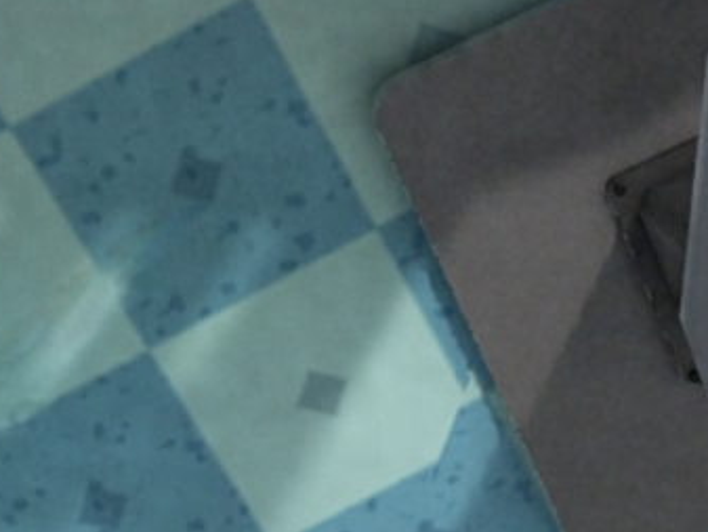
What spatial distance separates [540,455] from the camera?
1284mm

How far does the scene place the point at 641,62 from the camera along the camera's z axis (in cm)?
118.9

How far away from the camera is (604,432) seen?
1.283 meters

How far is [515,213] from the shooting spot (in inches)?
47.87

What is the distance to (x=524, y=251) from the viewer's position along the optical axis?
1.226 meters

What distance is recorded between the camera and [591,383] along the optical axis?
1.268 meters

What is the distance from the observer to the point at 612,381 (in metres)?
1.270

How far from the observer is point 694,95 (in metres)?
1.202

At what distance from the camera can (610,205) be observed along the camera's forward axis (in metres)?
1.222
